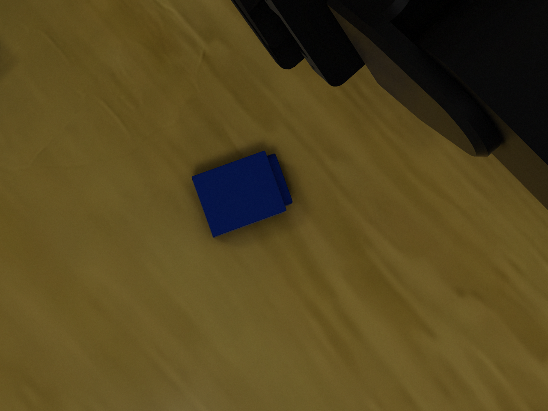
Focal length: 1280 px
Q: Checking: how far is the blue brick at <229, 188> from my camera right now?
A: 63.2cm
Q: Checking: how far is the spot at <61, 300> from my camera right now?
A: 65.7cm
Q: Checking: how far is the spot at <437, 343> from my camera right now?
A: 66.6cm
